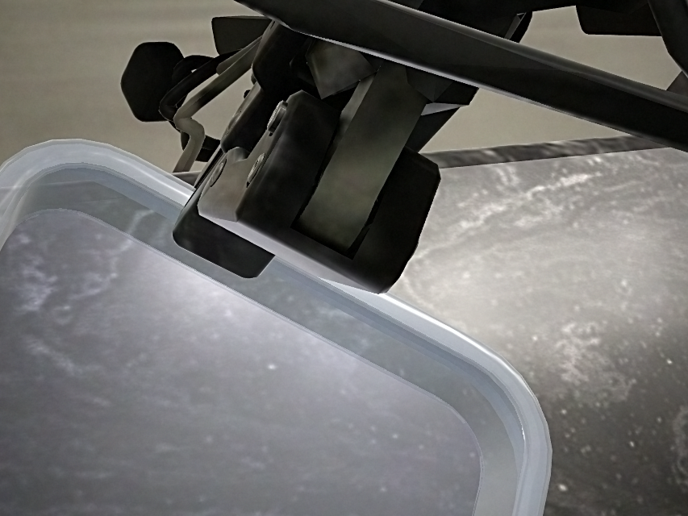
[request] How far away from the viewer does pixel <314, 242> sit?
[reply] approximately 0.220 m
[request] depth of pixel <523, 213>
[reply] approximately 0.455 m
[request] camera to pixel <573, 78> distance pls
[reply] approximately 0.122 m
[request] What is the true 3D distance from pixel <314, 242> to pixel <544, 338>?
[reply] approximately 0.221 m
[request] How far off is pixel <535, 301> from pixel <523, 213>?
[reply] approximately 0.033 m
